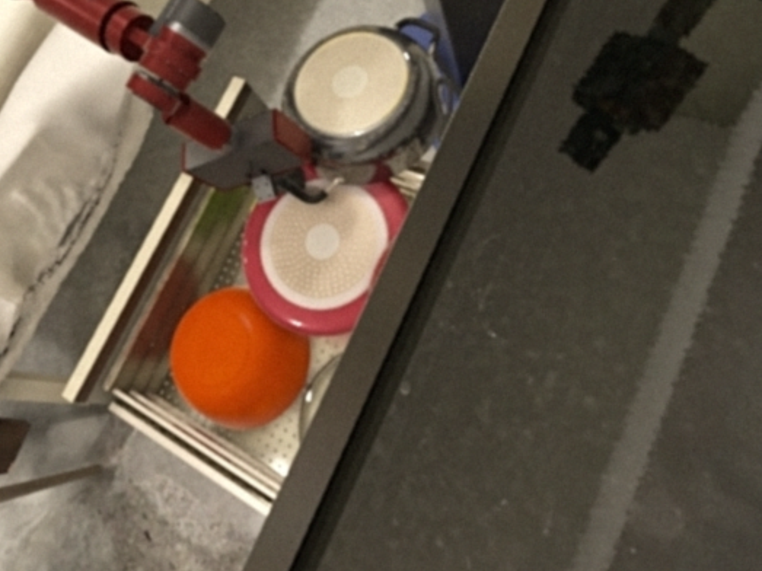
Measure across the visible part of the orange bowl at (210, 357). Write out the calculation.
Physical size: about 20.6 cm
Edge pixels: (183, 317), (291, 404)
Size in pixels = sqrt((291 - 183)^2 + (404 - 317)^2) = 139 px
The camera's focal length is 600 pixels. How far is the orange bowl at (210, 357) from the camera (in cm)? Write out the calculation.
Depth = focal length * physical size / size in pixels = 600 * 20.6 / 139 = 88.9 cm
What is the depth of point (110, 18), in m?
0.653
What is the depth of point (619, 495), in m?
0.419
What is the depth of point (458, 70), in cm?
140.2
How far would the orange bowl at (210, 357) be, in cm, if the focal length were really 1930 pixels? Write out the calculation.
Depth = focal length * physical size / size in pixels = 1930 * 20.6 / 139 = 286.0 cm
